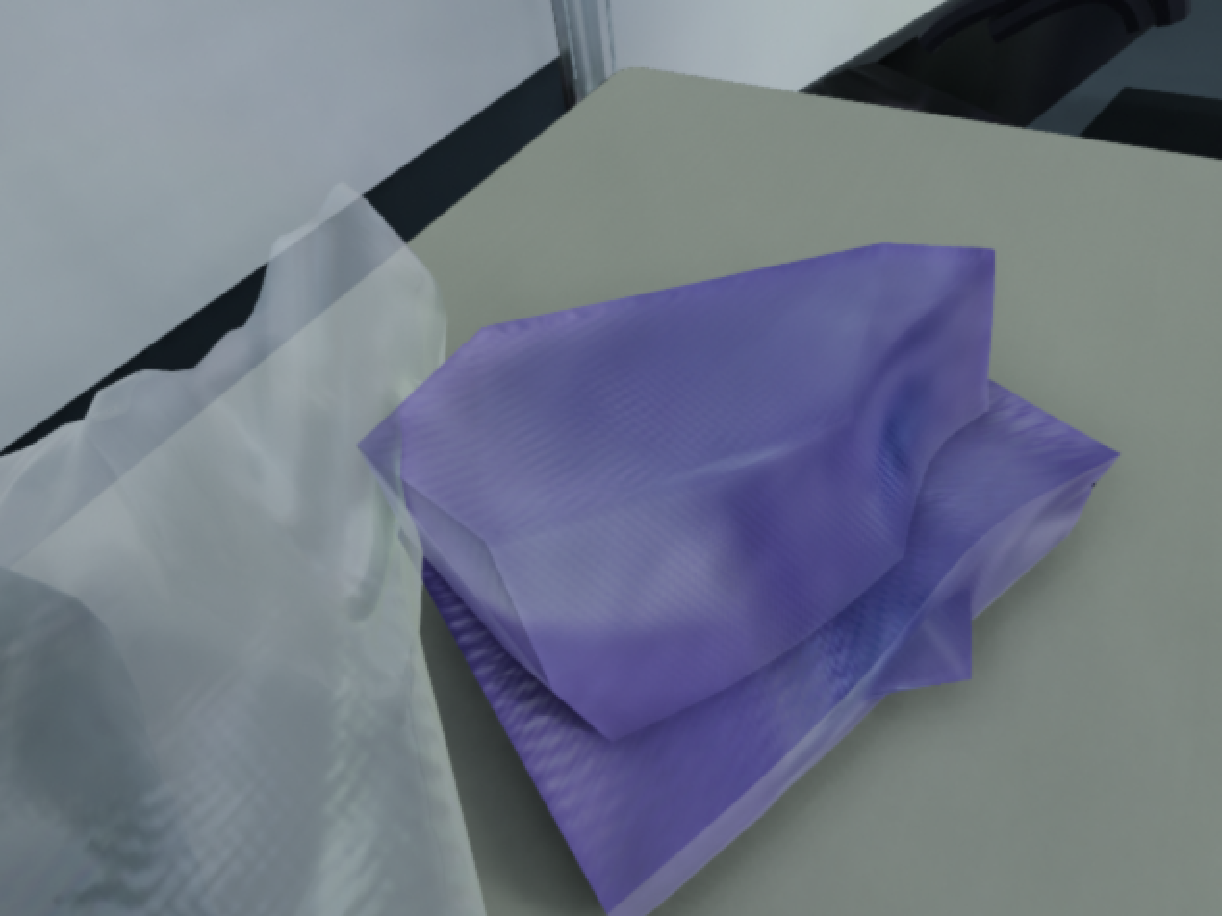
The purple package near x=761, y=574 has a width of 8.7 cm.
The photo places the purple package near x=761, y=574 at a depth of 11.2 cm.
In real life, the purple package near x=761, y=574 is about 12.4 cm long.
